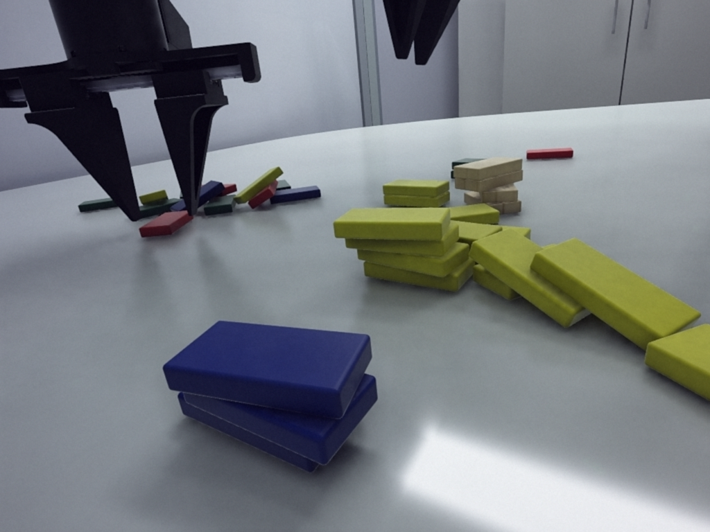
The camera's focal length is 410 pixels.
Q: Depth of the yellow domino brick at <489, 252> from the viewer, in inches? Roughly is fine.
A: 6 in from the camera.
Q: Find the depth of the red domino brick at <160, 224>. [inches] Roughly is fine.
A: The depth is 11 in.
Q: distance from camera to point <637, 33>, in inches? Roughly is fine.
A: About 60 in.
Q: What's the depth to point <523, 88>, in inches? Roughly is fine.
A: 70 in.
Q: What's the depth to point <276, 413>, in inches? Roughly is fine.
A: I'd say 3 in.
